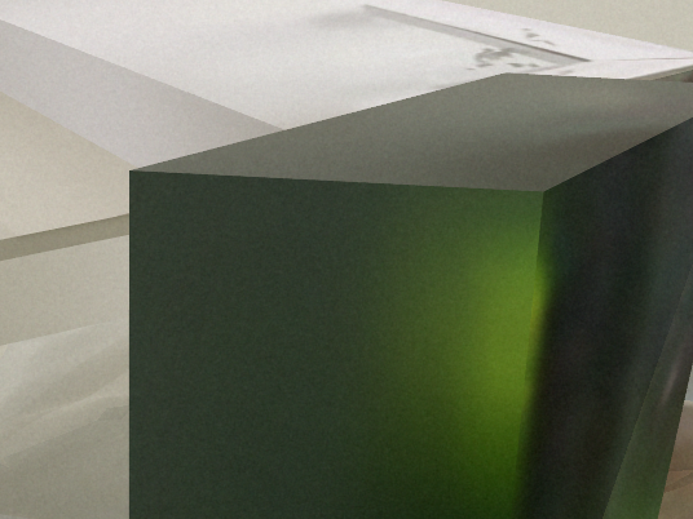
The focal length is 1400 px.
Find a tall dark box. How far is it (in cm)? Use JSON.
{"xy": [299, 493], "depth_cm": 17.7}
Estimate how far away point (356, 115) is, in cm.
18.5
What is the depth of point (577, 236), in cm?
15.5
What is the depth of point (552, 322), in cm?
15.7
